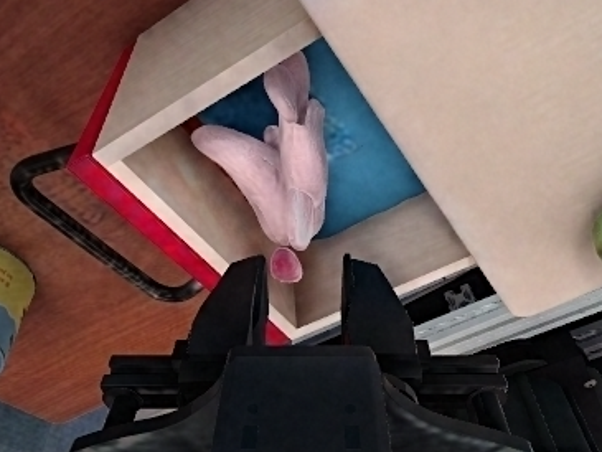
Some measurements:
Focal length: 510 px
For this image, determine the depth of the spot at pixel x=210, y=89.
around 136 mm
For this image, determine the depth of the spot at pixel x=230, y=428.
around 81 mm
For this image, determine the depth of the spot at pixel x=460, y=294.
around 375 mm
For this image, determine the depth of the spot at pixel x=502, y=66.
around 119 mm
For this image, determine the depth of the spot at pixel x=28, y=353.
around 346 mm
